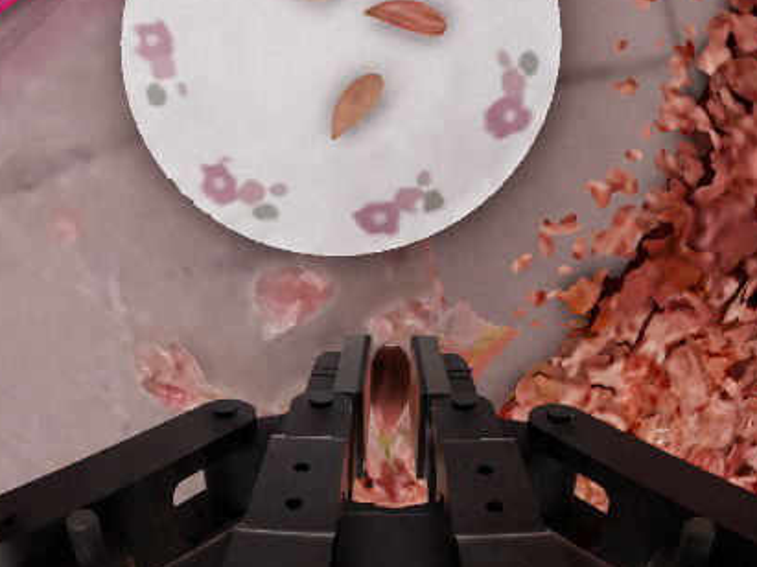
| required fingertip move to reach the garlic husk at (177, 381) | Left: 3.6 inches, down: 1.7 inches, forward: 3.1 inches. |
